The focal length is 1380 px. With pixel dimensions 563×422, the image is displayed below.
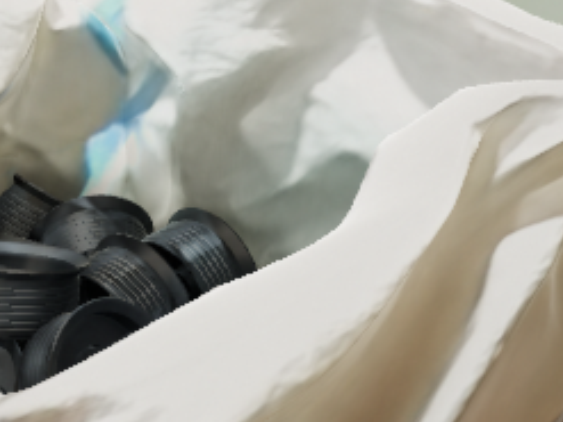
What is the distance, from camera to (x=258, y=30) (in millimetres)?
711

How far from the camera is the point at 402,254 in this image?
52.1 cm

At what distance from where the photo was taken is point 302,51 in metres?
0.719

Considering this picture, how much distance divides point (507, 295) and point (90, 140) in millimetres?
332

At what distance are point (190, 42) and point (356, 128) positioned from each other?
3.88 inches

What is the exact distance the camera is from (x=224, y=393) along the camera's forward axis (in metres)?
0.503

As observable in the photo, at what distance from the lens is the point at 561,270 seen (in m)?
0.593

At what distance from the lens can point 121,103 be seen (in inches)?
31.68

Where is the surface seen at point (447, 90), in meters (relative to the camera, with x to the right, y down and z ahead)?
(0.080, -0.059, 0.675)

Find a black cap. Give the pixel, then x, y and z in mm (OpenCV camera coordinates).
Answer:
[21, 277], at (-127, 32, 665)

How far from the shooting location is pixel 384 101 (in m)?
0.704

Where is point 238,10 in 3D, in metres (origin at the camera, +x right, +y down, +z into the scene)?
(-0.022, -0.104, 0.710)

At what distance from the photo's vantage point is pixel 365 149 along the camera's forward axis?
707 mm

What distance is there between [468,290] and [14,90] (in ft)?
1.036

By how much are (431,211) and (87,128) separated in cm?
32.9
